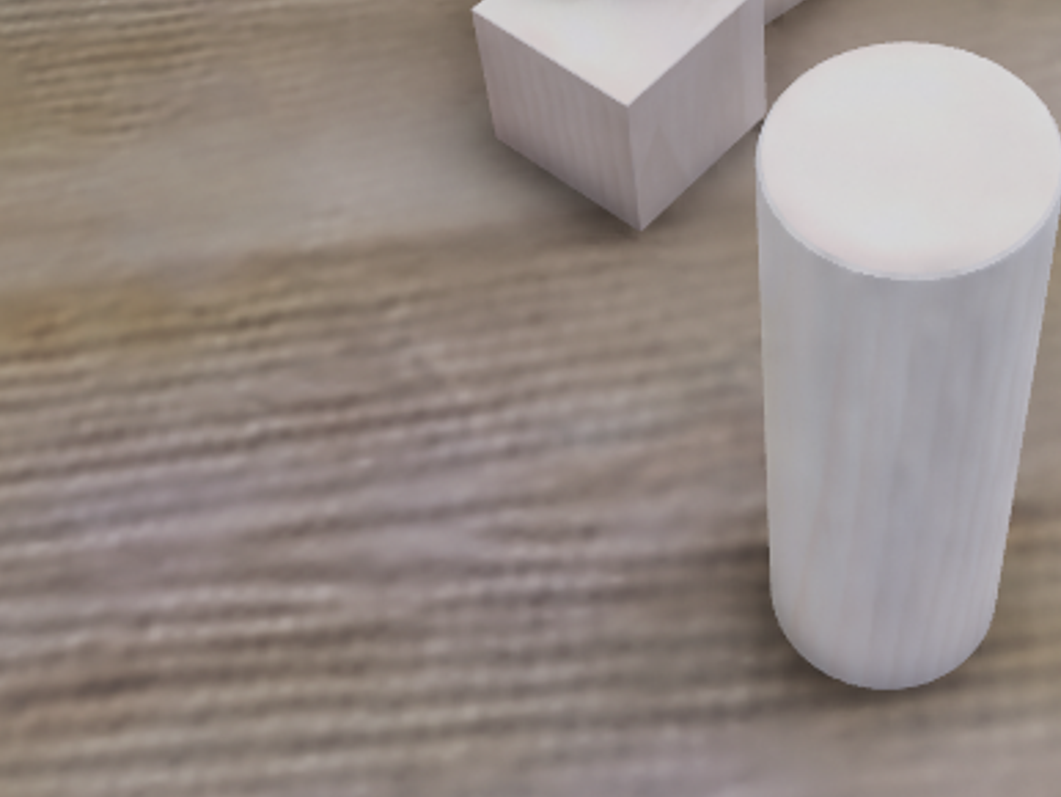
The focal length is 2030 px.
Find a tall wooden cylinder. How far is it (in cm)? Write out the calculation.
Pixel: (905, 531)
Edges: (761, 365), (1035, 365)
Apparent span = 1035 - 761 = 274 px
True span ~ 2.9 cm
Distance from the camera = focal length * true span / apparent span = 2030 * 2.9 / 274 = 21.5 cm
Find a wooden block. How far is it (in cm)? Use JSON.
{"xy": [592, 103], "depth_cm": 28.6}
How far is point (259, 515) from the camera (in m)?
0.279
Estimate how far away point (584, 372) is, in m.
0.290
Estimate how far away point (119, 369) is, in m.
0.295
